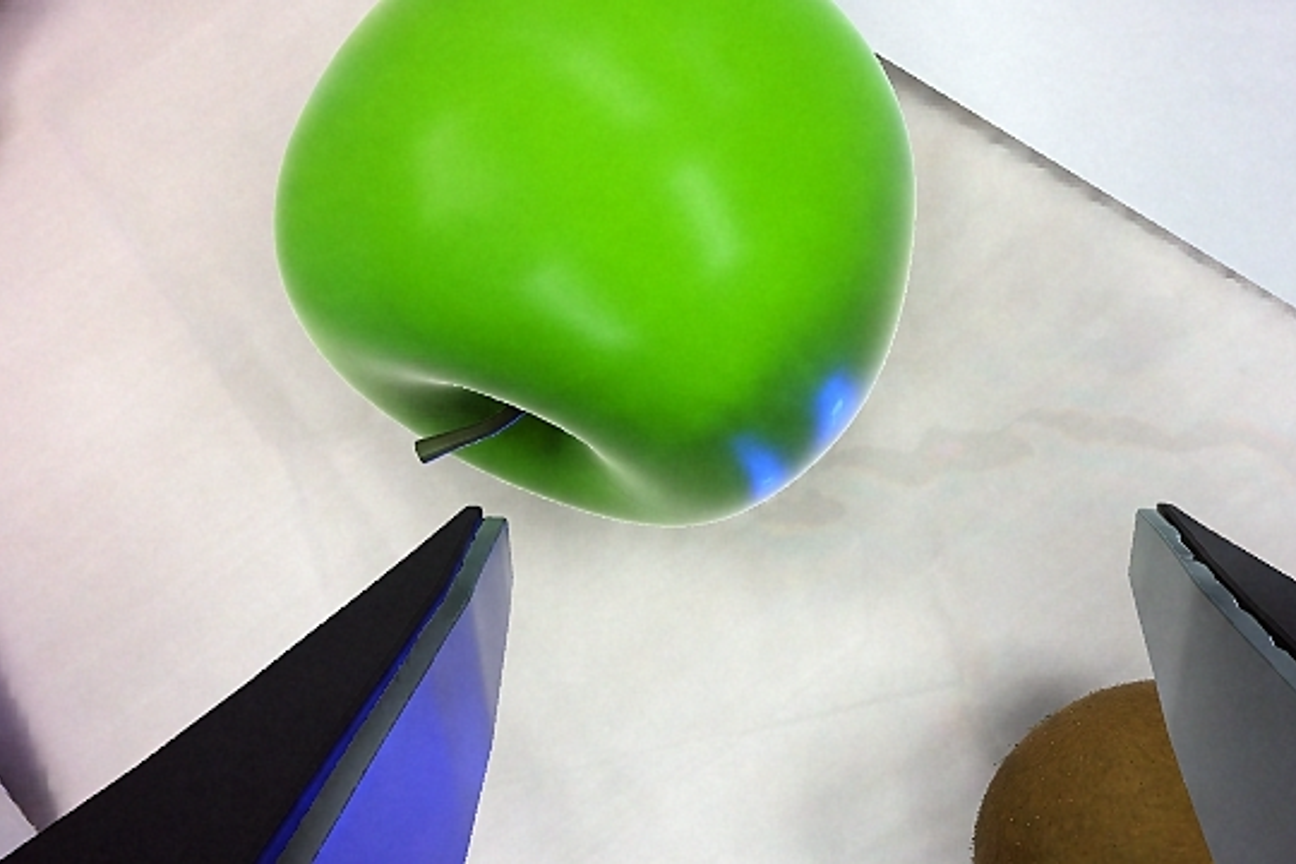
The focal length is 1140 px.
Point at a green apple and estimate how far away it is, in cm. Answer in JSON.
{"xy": [526, 272], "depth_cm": 11.4}
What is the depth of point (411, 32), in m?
0.12
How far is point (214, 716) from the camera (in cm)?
7.4
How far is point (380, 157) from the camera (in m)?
0.12
